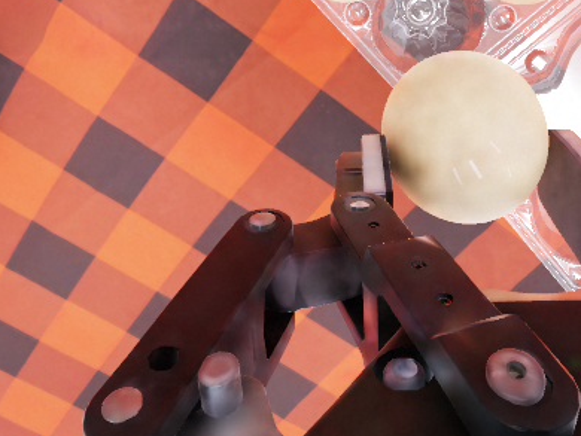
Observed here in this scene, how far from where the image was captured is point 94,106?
1.003 ft

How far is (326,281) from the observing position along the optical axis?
0.401 feet

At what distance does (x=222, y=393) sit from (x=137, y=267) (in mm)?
285

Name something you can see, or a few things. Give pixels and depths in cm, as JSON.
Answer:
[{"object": "egg", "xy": [489, 159], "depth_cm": 13.2}]

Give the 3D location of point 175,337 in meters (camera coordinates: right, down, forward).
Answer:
(-0.017, 0.018, 0.091)

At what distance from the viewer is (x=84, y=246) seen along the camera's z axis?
1.158ft

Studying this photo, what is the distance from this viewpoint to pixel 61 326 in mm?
387

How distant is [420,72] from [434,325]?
3.53 inches

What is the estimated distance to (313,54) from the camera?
0.280 metres

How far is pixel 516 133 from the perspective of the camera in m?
0.133

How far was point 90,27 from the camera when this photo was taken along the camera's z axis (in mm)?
284

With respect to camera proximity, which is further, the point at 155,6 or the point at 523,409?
the point at 155,6

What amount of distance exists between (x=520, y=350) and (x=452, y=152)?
6.9cm

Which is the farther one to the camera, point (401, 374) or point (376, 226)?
point (376, 226)

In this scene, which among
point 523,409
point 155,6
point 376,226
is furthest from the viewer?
point 155,6

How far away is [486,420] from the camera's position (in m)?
0.068

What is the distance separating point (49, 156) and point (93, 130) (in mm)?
31

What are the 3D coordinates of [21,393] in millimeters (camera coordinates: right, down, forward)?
(-179, 117, 422)
